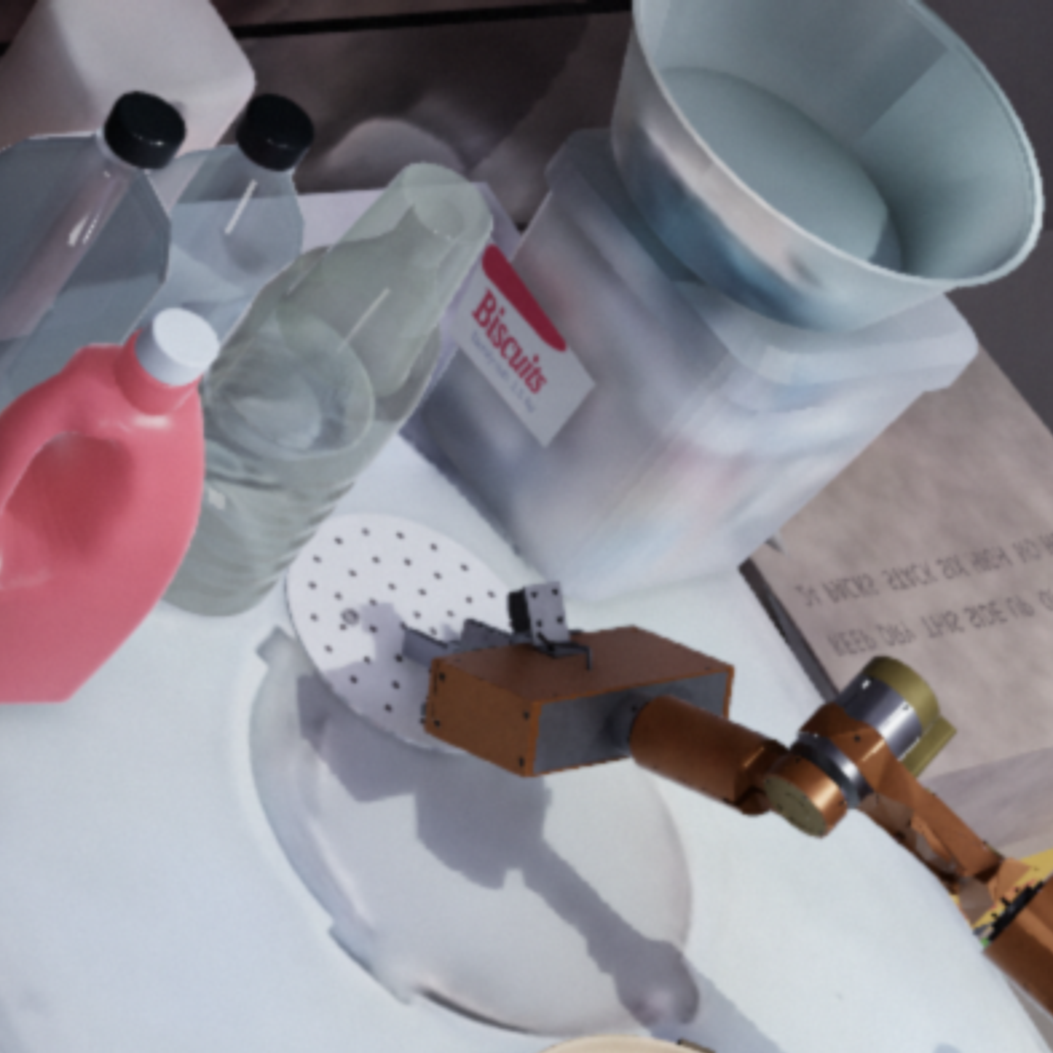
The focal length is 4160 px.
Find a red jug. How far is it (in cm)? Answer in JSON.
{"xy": [113, 494], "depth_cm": 208.2}
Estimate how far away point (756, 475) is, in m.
2.463
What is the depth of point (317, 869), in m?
2.244
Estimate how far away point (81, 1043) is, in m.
2.083
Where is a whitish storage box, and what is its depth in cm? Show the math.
Position in the image: (547, 352)
Endpoints: (456, 318), (803, 504)
Span in the image = sqrt((803 - 456)^2 + (504 - 318)^2) = 394 px
Actual span: about 24.9 cm
Distance from the camera = focal length * actual span / span in the image = 4160 * 24.9 / 394 = 262.9 cm
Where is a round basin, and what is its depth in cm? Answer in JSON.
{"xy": [829, 111], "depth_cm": 249.7}
